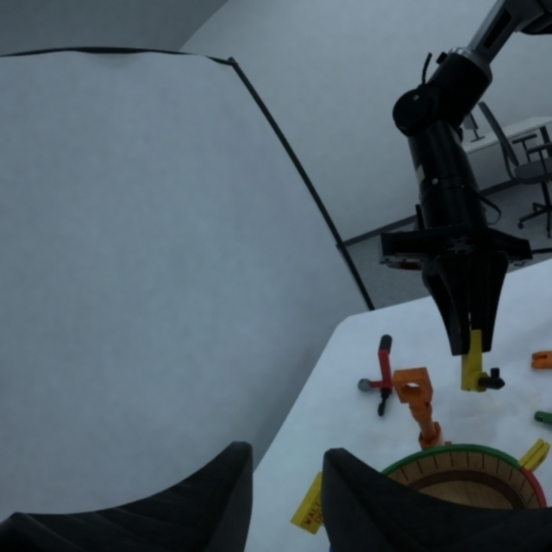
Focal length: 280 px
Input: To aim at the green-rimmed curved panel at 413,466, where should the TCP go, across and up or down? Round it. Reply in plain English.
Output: I'd say 14 centimetres right and 12 centimetres down.
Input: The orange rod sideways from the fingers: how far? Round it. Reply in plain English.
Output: 13 centimetres right or so.
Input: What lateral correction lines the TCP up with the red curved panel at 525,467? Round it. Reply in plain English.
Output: My estimate is 21 centimetres right.
